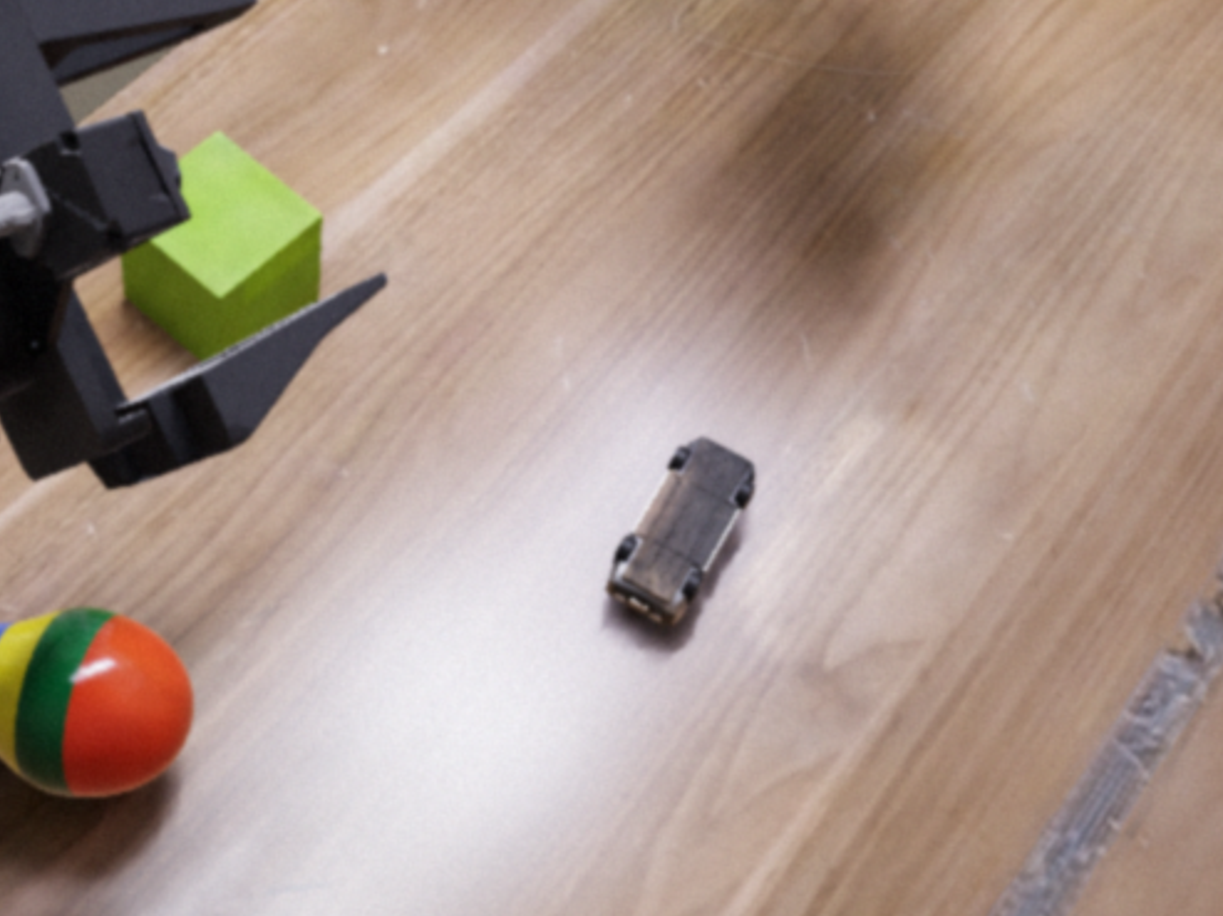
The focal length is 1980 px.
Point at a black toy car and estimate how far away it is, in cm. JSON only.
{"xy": [685, 510], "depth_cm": 70.3}
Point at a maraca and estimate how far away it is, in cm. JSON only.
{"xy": [65, 678], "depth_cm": 60.8}
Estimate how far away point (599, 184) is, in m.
0.810
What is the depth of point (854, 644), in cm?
70.8
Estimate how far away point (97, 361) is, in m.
0.513
